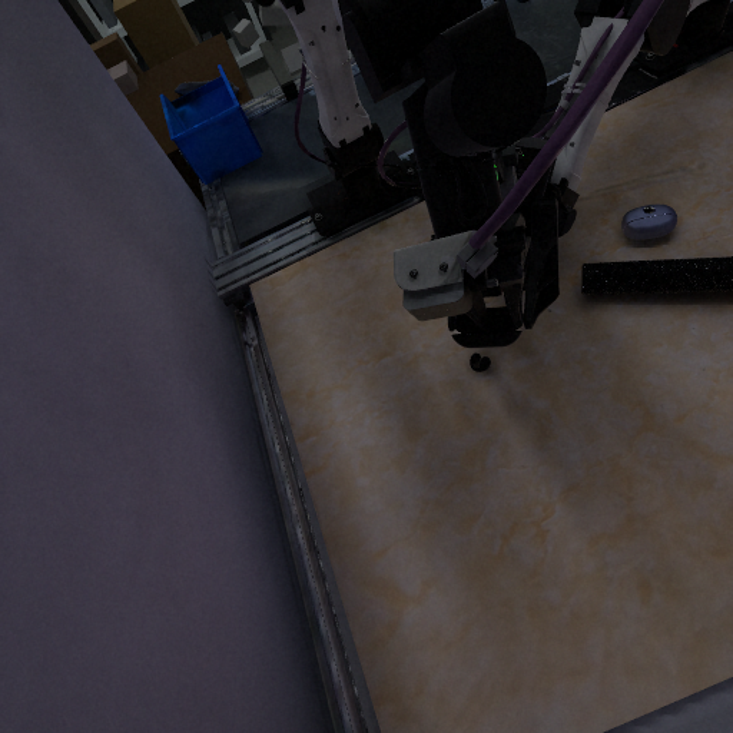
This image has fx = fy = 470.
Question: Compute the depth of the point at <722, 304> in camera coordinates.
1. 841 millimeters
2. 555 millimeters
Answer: 2

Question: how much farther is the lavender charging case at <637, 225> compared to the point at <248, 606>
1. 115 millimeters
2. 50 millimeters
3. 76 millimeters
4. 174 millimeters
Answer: 4

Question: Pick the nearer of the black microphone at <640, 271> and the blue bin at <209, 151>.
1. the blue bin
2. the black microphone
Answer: 2

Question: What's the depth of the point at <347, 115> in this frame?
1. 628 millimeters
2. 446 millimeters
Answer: 1

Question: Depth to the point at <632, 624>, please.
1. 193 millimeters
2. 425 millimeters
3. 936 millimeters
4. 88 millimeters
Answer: 2

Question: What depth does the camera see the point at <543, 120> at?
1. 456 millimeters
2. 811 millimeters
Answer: 2

